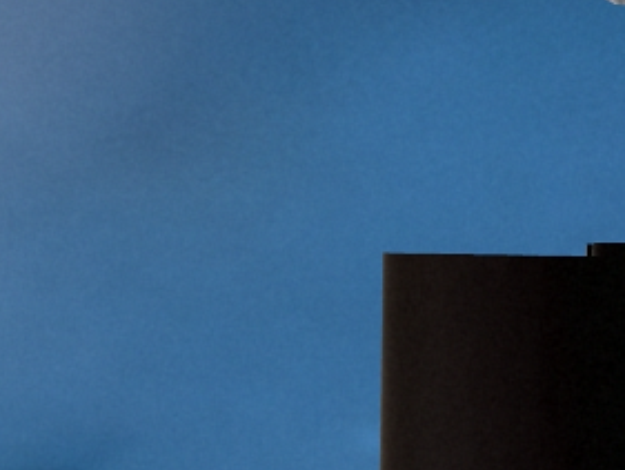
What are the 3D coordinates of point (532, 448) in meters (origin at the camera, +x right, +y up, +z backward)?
(0.008, -0.008, -0.043)

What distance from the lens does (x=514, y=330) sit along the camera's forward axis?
0.04m

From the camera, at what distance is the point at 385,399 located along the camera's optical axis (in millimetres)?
47

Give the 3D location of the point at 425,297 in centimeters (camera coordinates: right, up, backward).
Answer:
(0.5, -0.2, -4.5)

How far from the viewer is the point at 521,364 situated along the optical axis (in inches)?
1.69

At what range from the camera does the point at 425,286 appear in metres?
0.04

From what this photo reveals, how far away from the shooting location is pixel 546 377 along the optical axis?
43 millimetres

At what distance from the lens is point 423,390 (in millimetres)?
45

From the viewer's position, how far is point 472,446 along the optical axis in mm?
43

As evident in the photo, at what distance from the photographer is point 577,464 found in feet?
0.14

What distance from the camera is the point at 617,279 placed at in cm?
4.4
